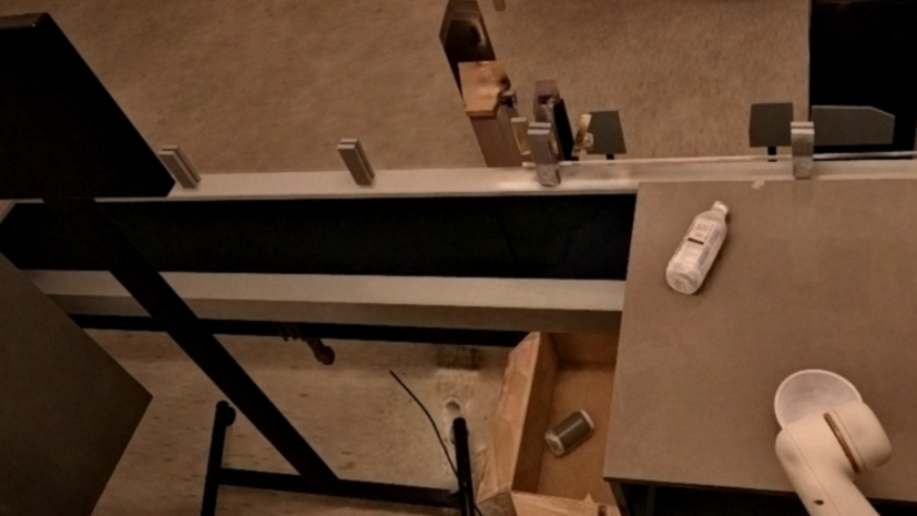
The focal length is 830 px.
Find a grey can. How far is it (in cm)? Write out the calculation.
Location: (569, 434)
Edge pixels: (550, 446), (589, 417)
Size in pixels = √((589 − 550)² + (446 − 417)²) = 49 px
True size ≈ 12.6 cm
Depth = focal length × true size / size in pixels = 830 × 12.6 / 49 = 213.4 cm
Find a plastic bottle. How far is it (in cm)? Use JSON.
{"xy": [695, 266], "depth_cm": 152.4}
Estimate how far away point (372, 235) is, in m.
2.16
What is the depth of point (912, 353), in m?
1.37
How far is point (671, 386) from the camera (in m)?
1.43
